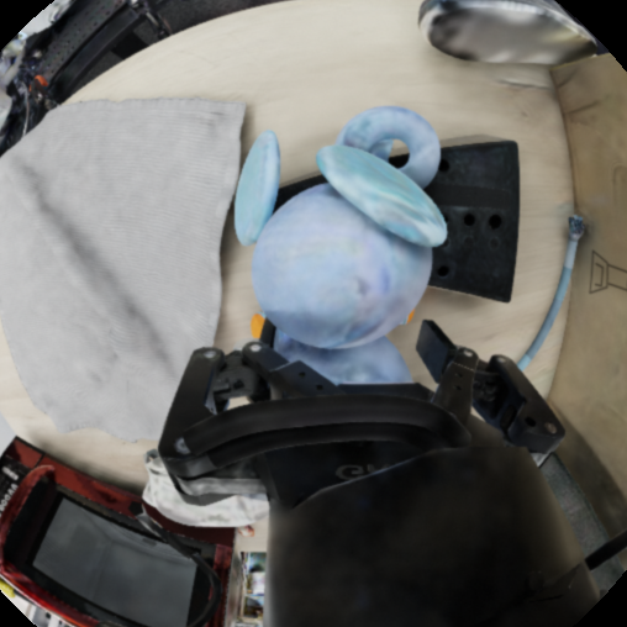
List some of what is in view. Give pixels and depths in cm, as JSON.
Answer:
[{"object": "blue cord", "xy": [575, 233], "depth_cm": 20.0}, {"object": "grey cloth", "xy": [122, 290], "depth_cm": 22.1}, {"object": "blue plush toy", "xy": [316, 257], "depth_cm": 10.3}]

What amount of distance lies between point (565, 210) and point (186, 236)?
0.385 meters

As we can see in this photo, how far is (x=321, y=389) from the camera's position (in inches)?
3.44

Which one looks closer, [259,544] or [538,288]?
[538,288]

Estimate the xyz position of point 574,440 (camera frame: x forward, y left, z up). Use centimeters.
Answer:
(23.7, -36.1, -16.9)

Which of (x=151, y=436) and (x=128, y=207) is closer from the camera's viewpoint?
(x=128, y=207)

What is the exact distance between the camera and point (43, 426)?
0.301 metres

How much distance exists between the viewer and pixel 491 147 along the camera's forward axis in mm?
150

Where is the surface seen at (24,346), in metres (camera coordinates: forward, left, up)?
(0.238, 0.403, -0.042)

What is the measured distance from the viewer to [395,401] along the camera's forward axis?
46mm

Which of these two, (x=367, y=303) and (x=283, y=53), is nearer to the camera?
(x=367, y=303)

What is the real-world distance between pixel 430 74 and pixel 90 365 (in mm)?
447

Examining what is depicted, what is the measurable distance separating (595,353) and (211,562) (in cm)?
55.9

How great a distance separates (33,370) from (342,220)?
1.497 ft

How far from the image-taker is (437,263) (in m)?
0.192

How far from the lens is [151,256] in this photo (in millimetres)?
211

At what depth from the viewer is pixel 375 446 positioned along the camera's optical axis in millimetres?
73

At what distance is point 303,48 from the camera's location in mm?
154
